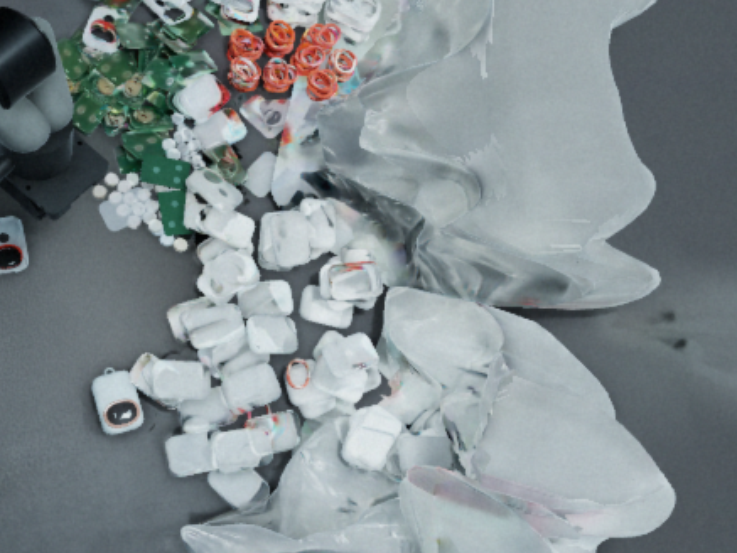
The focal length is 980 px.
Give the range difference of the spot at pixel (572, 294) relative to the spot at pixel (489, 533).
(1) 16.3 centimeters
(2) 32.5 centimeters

(1) 16.3 centimeters

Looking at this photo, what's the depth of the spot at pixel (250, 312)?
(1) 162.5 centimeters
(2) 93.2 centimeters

(2) 93.2 centimeters

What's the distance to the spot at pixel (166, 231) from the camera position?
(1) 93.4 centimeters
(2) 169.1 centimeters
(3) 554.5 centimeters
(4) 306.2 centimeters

(1) 93.4 centimeters

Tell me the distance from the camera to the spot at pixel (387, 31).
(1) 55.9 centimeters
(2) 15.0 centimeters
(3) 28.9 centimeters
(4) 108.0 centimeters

(4) 108.0 centimeters

